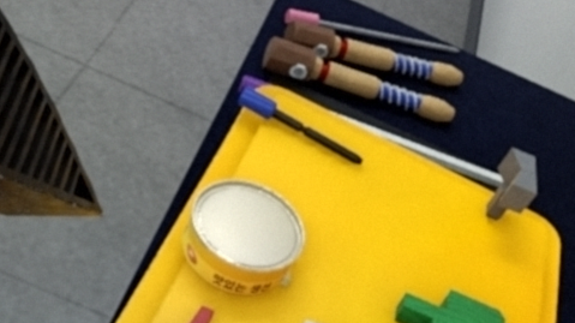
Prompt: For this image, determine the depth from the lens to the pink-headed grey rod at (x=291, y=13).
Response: The camera is 101.2 cm from the pink-headed grey rod at (x=291, y=13).

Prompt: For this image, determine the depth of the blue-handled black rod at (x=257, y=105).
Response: The camera is 69.3 cm from the blue-handled black rod at (x=257, y=105).

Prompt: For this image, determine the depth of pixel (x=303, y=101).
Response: The camera is 74.8 cm from pixel (x=303, y=101).

